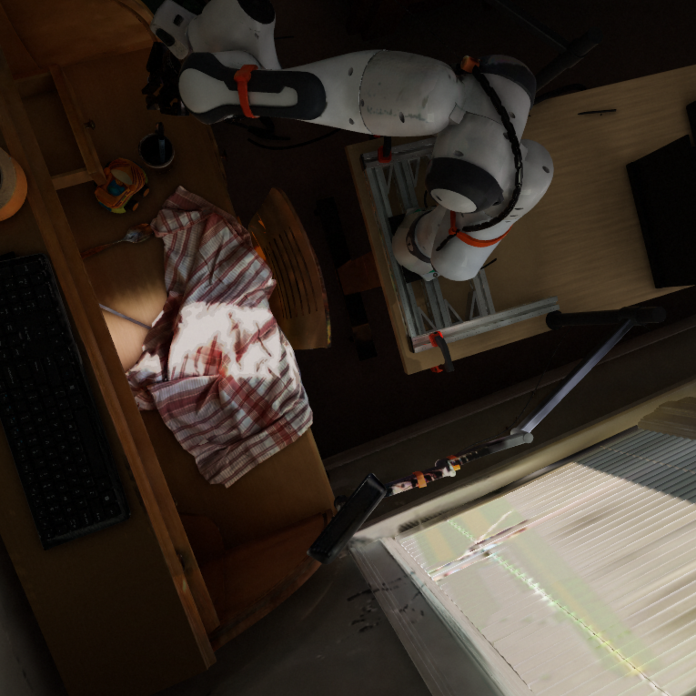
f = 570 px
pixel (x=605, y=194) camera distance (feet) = 5.2
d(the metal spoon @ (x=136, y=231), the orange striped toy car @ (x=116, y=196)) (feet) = 0.3
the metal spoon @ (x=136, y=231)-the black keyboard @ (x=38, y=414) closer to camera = black keyboard
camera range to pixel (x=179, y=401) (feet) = 4.4
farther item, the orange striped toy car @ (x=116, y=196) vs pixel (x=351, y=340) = pixel (x=351, y=340)
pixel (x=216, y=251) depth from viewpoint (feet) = 4.5
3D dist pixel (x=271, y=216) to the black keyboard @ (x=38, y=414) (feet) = 2.6
